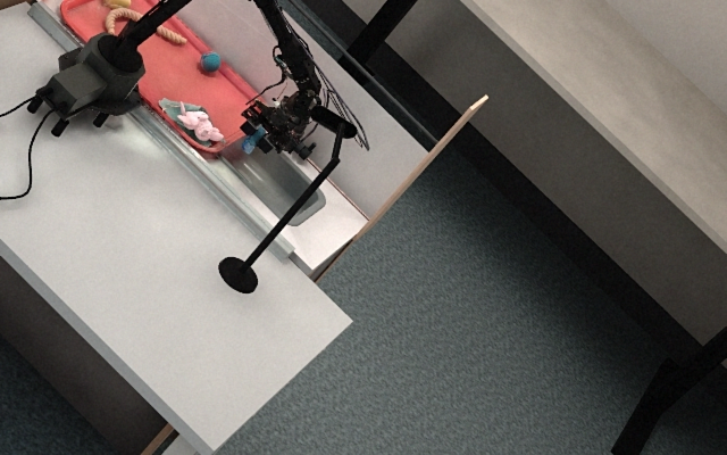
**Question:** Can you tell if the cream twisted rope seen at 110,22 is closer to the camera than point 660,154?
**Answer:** Yep

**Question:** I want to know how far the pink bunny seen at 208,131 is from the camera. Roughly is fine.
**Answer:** 2.9 metres

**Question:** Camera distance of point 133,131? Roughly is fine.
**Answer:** 2.9 metres

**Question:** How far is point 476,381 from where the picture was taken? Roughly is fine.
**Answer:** 4.4 metres

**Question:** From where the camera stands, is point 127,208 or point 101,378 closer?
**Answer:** Point 127,208

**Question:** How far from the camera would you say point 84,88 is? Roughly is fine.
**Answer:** 2.7 metres

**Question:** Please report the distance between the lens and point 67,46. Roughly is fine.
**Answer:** 2.9 metres

